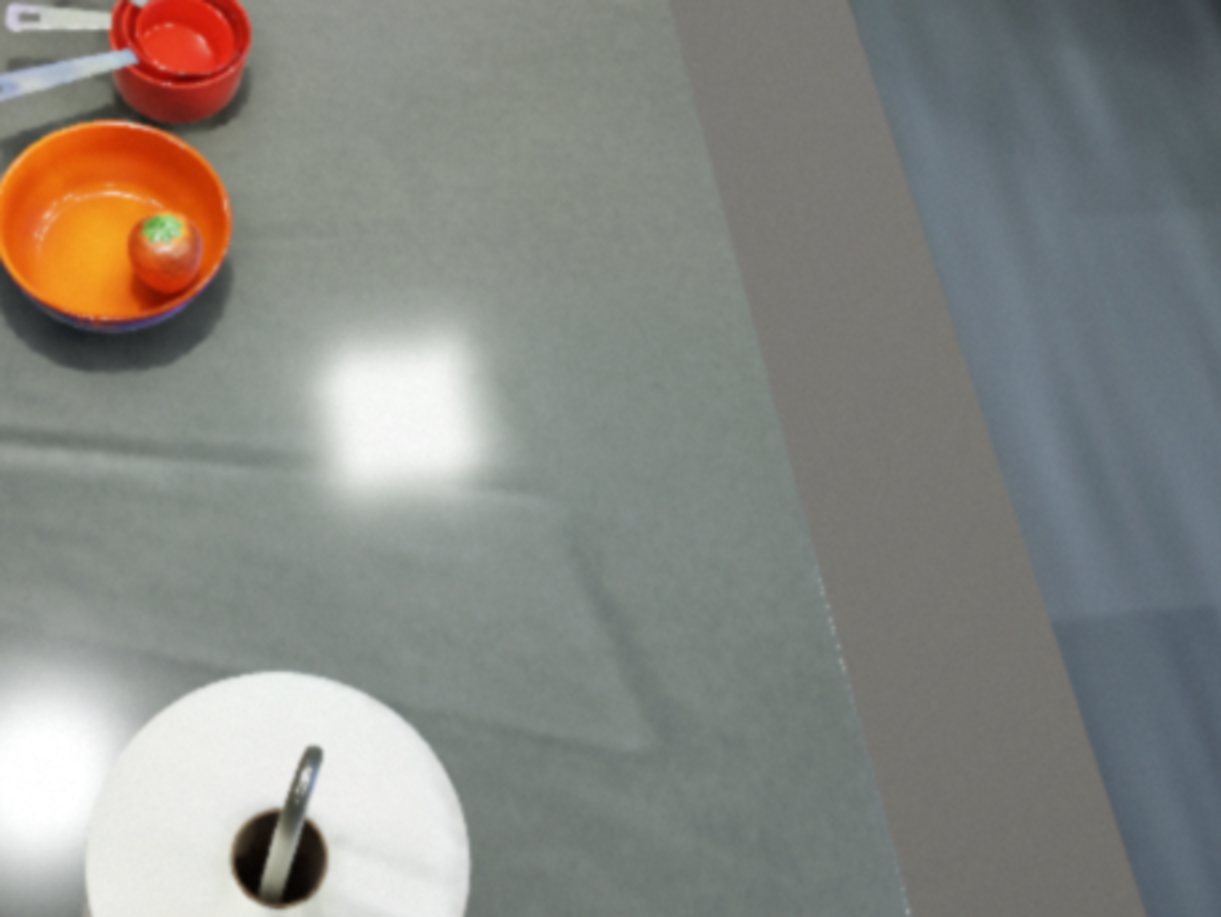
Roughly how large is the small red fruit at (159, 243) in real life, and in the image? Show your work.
True size: about 4.6 cm
Edge pixels: (137, 221), (193, 277)
Apparent size = sqrt((193 - 137)^2 + (277 - 221)^2) = 79 px
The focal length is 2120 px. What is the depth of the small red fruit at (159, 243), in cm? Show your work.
Depth = focal length * true size / apparent size = 2120 * 4.6 / 79 = 123.4 cm
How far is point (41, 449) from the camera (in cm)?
121.8
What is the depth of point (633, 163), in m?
1.40
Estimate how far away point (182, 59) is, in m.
1.37
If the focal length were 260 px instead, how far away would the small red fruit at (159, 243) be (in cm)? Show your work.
Depth = focal length * true size / apparent size = 260 * 4.6 / 79 = 15.1 cm
